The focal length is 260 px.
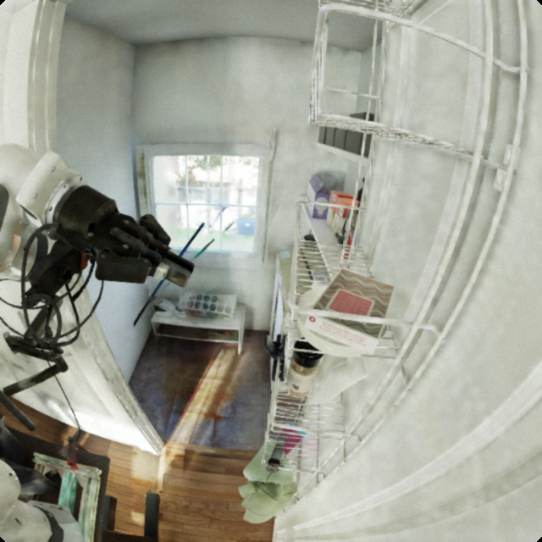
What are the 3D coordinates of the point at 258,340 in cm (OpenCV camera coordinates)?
(-10.4, 59.4, 216.7)

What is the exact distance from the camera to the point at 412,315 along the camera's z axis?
0.232 metres

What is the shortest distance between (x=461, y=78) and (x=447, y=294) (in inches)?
7.11

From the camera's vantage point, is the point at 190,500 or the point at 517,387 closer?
the point at 517,387

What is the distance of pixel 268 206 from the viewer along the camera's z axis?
1690 mm

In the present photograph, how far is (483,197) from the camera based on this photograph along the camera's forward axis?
12.7 centimetres

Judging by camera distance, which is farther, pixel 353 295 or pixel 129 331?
pixel 129 331

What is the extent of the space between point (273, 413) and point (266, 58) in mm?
1715

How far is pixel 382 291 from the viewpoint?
0.822ft

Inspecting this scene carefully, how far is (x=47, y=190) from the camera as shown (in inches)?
7.59

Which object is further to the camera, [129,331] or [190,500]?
[129,331]

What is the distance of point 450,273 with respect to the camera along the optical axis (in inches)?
6.99

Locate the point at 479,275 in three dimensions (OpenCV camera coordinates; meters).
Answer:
(0.133, 0.003, 0.130)

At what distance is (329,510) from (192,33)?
6.525 ft

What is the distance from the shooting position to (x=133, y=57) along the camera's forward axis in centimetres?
111.7

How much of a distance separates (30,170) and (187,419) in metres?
1.694

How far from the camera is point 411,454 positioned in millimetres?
158
